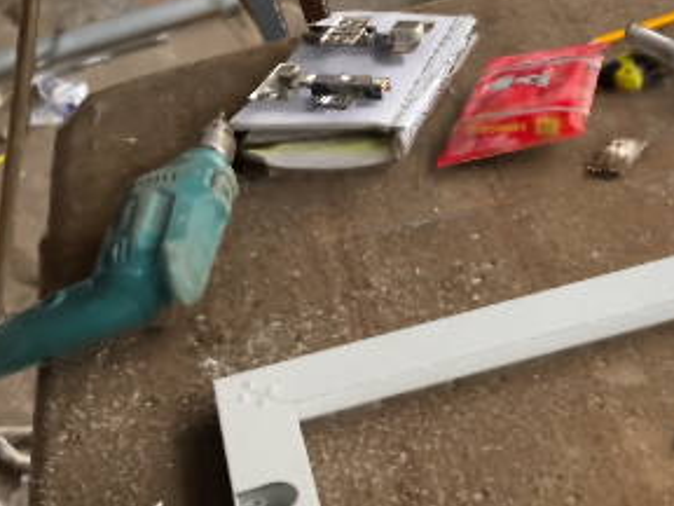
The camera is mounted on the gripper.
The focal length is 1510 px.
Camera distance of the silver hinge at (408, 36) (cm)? about 126.5cm
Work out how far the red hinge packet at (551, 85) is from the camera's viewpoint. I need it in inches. about 45.6in
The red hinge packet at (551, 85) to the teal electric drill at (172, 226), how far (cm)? about 32.3cm
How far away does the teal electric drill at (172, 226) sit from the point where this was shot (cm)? about 103.6cm
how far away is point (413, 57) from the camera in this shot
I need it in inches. about 49.7in
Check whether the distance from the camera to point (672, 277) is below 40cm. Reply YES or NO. NO
